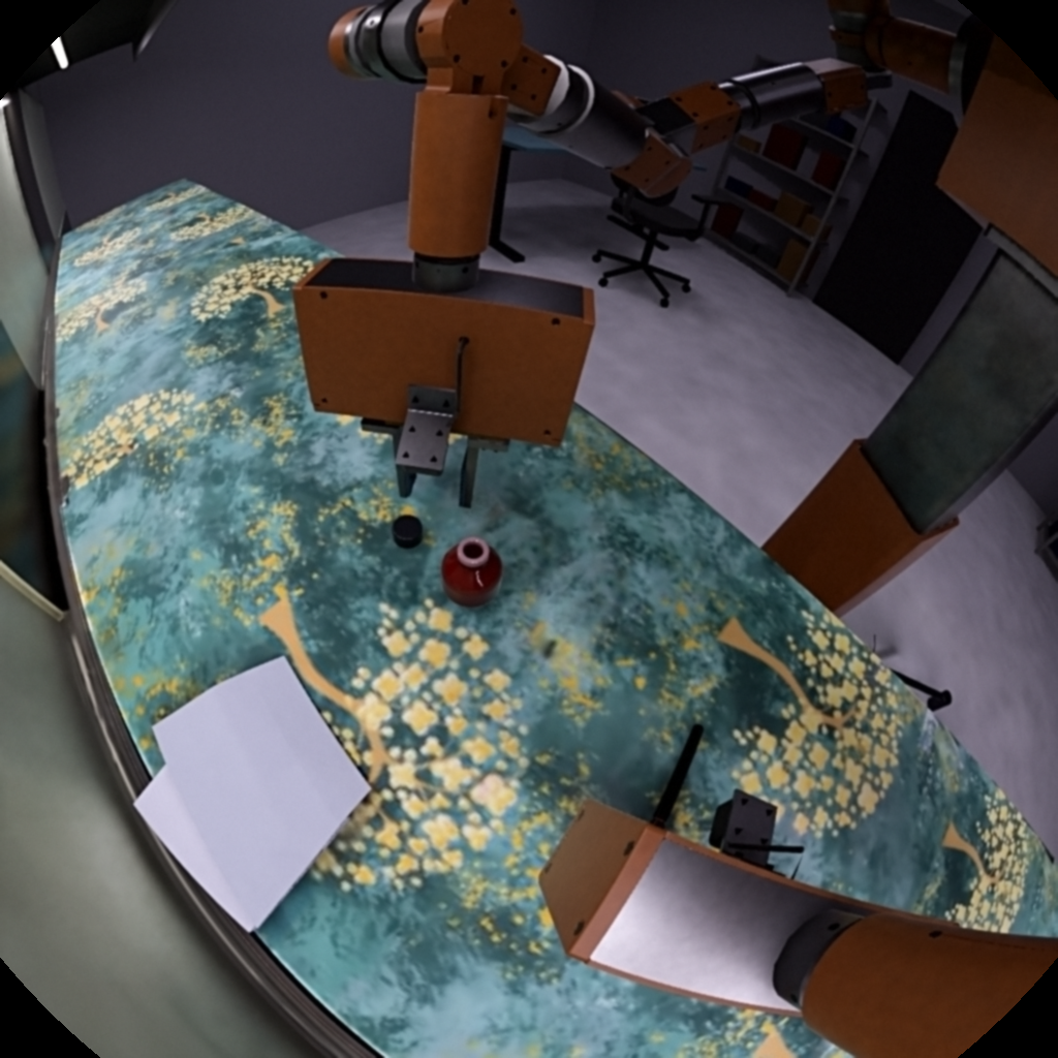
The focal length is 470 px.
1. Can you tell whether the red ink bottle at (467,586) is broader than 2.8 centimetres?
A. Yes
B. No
A.
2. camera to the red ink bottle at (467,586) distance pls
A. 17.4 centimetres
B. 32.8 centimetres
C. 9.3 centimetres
B.
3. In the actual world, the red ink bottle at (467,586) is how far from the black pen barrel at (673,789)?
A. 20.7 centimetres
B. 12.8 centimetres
A.
